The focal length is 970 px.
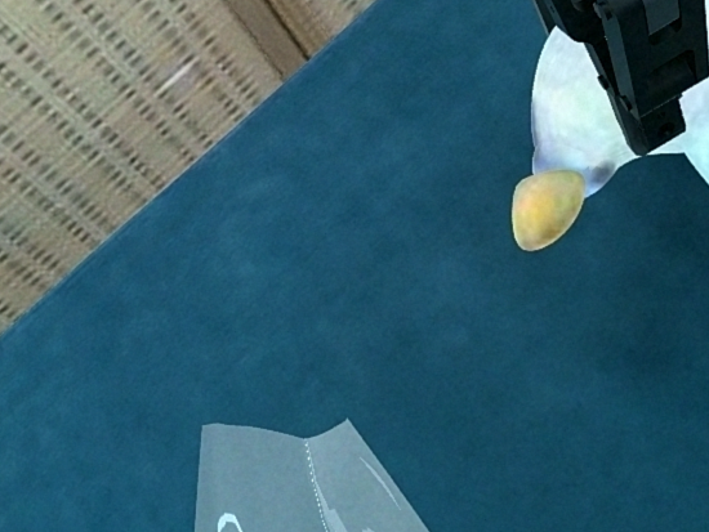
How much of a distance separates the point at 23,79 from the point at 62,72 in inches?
1.28

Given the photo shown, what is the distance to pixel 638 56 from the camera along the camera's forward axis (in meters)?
0.26

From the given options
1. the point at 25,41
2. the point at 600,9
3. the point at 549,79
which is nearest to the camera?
the point at 600,9

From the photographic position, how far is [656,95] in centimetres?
28.1

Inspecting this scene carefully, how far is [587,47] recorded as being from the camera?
300 mm

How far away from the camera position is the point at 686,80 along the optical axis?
0.28m

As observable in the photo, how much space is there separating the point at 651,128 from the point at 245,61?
26.09 inches

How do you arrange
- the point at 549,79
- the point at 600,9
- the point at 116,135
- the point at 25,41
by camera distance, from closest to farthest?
the point at 600,9, the point at 549,79, the point at 25,41, the point at 116,135

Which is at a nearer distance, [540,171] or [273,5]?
[540,171]

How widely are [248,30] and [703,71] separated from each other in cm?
68.6

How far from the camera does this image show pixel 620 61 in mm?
265

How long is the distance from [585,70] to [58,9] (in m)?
0.59

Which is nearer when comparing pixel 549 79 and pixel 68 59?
pixel 549 79

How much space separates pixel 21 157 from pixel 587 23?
678mm

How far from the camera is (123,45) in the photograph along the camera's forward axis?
0.85 meters

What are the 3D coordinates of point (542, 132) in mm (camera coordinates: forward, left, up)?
(351, -69, 49)

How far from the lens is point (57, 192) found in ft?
2.95

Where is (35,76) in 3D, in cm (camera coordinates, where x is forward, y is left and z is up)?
(82.7, 26.9, 16.0)

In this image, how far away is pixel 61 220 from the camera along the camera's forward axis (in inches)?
36.12

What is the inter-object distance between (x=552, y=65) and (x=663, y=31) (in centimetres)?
8.7

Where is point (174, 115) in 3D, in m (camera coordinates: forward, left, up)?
(0.921, 0.170, 0.142)

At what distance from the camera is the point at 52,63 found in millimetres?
828
